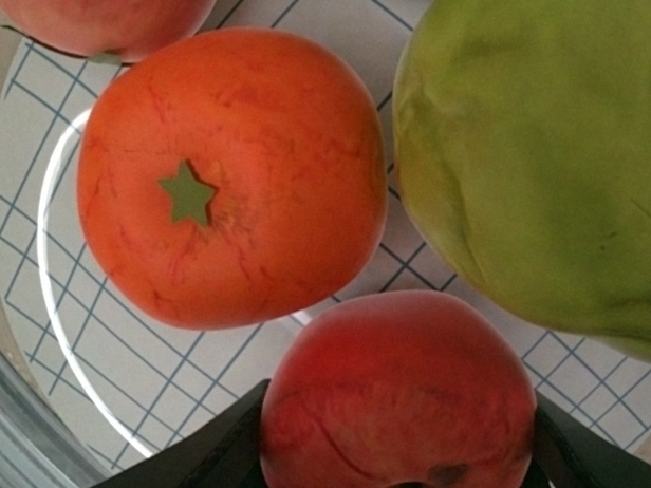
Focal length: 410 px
**How far is it from the orange-red round fruit located at (234, 134) over to point (45, 158)?**
9.9 centimetres.

**Which is the closer of the two, the red apple located at (429, 390) or the yellow-green fruit located at (613, 152)?**
The yellow-green fruit.

**What depth would a depth sensor at the camera report for the orange-red round fruit located at (234, 134)?**
5.2 centimetres.

**Not the pixel distance, the real one: how far is the yellow-green fruit located at (613, 152) from point (488, 423)?**
4.6 centimetres.

**between point (488, 423) and point (426, 295) which is further from camera**
Point (426, 295).

**distance camera point (45, 158)**
11.0 centimetres.

**Determine the distance from point (154, 405) to the red apple located at (429, 390).**
10.9 centimetres.

**Quick check: how far is point (426, 295) from point (209, 326)?**
4.8 centimetres.

